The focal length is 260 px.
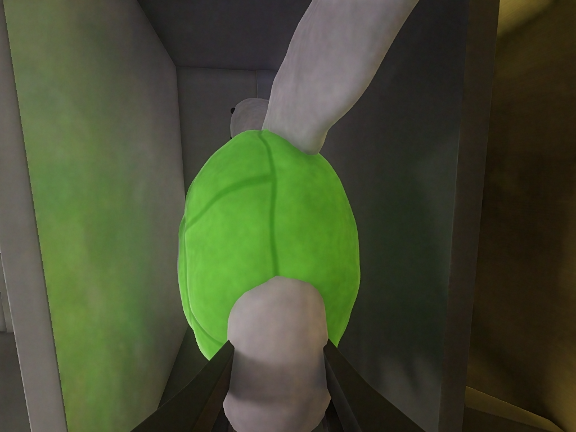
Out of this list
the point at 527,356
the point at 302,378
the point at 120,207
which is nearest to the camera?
the point at 302,378

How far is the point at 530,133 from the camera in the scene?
0.21m

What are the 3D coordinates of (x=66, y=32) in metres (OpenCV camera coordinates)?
(-0.113, -0.094, 0.133)

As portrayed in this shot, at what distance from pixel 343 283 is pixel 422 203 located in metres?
0.07

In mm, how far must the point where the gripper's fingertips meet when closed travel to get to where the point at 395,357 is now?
117

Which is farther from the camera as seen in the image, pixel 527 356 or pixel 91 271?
pixel 527 356

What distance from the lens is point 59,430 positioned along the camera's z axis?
4.79 inches

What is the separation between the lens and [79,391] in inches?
5.18

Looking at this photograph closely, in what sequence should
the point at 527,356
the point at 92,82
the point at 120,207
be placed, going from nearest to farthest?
the point at 92,82 < the point at 120,207 < the point at 527,356

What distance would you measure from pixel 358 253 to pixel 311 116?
0.08 meters

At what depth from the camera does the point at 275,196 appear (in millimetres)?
105

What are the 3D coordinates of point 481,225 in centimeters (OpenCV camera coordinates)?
(19.3, 1.0, 25.9)

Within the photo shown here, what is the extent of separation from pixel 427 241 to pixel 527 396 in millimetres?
207

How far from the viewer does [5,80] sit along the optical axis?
0.330ft

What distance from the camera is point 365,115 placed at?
8.07 inches

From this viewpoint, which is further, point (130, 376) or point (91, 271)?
point (130, 376)

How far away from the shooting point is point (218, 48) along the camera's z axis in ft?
1.04

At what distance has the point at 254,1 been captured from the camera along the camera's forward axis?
0.24 meters

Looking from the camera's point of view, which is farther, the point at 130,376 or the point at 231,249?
the point at 130,376

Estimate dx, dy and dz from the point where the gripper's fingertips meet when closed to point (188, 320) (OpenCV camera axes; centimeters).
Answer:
(-4.8, 0.3, 3.5)

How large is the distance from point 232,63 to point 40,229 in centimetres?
33.1

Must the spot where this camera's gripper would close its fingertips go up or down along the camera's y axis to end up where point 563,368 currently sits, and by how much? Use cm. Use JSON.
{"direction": "down", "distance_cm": 6.4}

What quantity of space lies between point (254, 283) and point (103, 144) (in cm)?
14.3

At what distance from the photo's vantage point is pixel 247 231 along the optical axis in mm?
100

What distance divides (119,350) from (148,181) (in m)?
0.14

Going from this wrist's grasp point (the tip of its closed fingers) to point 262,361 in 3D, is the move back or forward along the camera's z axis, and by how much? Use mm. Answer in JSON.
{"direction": "back", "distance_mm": 22}

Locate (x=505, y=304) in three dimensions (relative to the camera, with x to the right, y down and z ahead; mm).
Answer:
(200, 81, 238)
